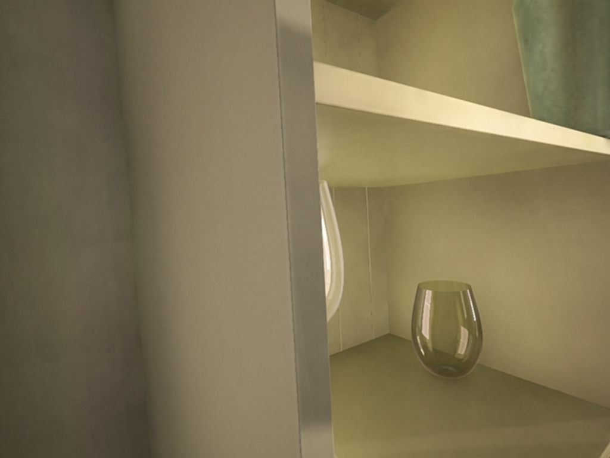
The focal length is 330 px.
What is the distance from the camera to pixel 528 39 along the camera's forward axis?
0.920ft

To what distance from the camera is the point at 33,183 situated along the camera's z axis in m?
0.308

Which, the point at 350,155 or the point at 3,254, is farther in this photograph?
the point at 3,254

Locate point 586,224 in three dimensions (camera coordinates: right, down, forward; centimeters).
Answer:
(27.2, -0.4, 32.2)

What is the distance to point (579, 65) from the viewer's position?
25.3cm

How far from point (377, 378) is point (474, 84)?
14.56 inches

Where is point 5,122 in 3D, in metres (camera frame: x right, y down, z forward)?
(-0.266, -0.095, 0.296)

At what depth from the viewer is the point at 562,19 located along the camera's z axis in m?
0.254

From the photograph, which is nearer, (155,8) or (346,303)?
(155,8)

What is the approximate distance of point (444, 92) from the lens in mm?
430

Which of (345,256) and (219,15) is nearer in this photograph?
(219,15)

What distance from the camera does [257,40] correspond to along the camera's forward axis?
0.096 meters

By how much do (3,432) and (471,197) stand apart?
0.537 metres

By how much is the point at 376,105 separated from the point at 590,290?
1.130 feet

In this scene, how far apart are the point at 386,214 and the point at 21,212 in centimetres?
44.6

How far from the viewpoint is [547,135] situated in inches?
7.65

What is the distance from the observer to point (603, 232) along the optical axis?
1.023 ft
